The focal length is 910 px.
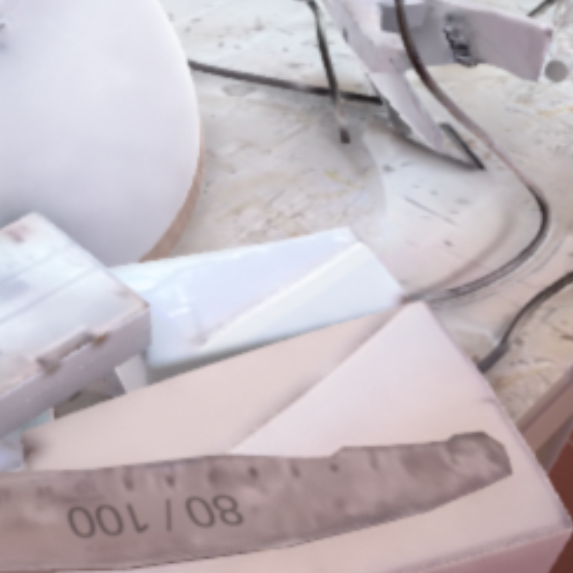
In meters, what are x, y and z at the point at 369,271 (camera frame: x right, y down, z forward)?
(0.024, -0.004, 0.268)

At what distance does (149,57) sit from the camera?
11.94 inches

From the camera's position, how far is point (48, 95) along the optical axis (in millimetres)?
263

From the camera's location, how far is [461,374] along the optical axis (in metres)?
0.238

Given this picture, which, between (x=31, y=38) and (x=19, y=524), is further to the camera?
(x=31, y=38)

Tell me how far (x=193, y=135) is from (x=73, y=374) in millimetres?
136

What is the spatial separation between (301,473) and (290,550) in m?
0.020

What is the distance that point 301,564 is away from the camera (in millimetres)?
194

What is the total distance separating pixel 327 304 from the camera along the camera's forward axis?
0.257 m

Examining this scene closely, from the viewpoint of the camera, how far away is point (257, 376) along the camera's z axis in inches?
9.09

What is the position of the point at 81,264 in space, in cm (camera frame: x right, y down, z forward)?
(-5.4, -0.6, 23.9)

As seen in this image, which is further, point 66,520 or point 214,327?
point 214,327

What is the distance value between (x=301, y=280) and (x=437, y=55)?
13.5 cm

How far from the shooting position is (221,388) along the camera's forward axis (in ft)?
0.745

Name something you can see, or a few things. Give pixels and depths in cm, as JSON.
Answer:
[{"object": "small white box", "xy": [12, 292], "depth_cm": 22.9}, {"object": "greyish mauve nail file", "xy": [43, 541], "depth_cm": 19.0}]

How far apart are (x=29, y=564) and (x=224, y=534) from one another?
1.66 inches

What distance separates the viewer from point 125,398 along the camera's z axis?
223 mm
